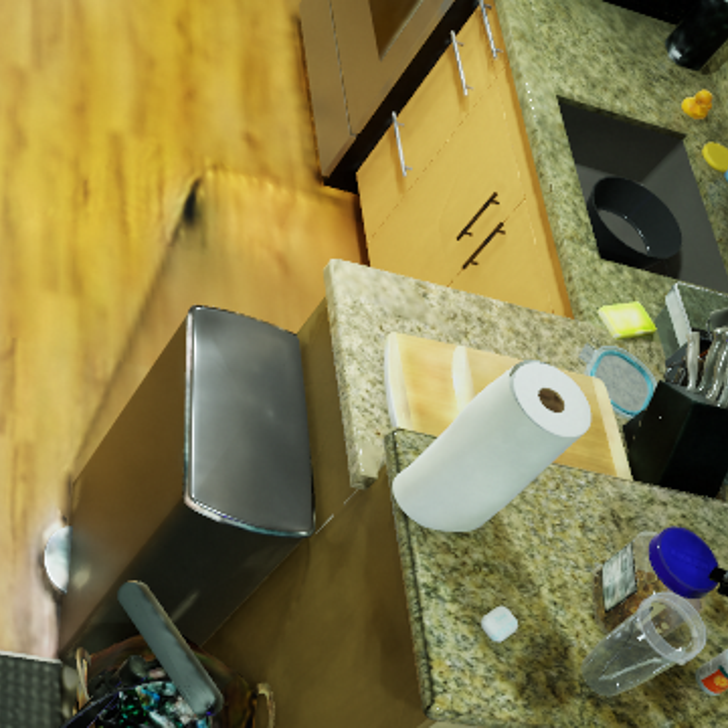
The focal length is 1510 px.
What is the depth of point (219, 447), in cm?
270.6
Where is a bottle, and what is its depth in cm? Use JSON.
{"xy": [716, 680], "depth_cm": 236.5}
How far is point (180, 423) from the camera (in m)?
2.744
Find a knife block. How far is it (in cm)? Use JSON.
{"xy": [666, 451], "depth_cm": 267.7}
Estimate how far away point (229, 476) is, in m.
2.677
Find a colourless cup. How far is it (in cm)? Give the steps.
Location: (629, 650)
Endpoints: (598, 693), (693, 607)
Apparent size = sqrt((693 - 598)^2 + (693 - 607)^2) = 128 px
Physical size: about 19.8 cm
Depth = focal length * physical size / apparent size = 1510 * 19.8 / 128 = 233.6 cm
